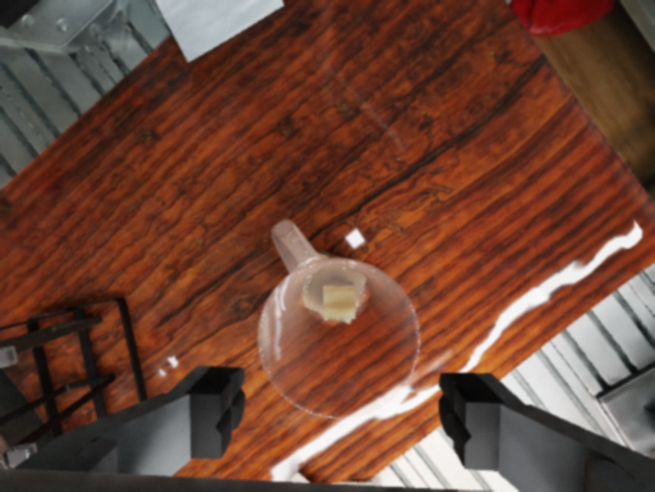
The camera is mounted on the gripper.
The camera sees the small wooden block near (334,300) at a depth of 23.7 centimeters.
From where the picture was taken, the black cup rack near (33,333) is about 31.0 centimeters away.
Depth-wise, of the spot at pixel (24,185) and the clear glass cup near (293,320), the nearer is the clear glass cup near (293,320).
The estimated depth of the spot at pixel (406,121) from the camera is 32.2 centimeters.
